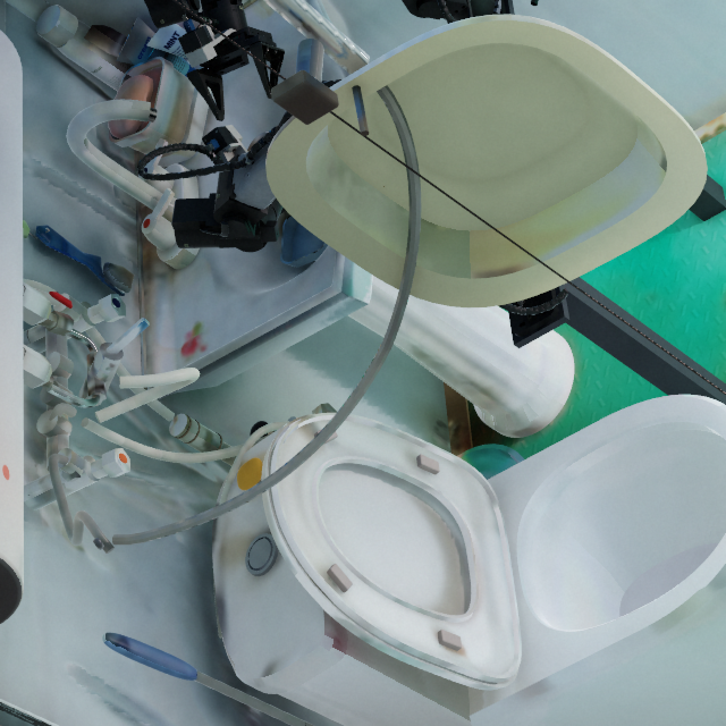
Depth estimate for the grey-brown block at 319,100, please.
roughly 2.46 m
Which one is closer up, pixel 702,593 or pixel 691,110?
pixel 702,593
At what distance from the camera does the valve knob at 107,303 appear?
roughly 3.64 m
